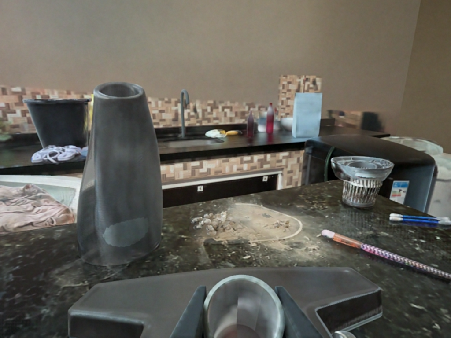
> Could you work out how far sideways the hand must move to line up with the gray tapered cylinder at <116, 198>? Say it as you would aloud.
Left by eleven centimetres
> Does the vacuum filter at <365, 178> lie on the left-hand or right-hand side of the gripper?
Right
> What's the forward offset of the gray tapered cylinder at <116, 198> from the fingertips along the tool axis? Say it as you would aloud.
Fifteen centimetres
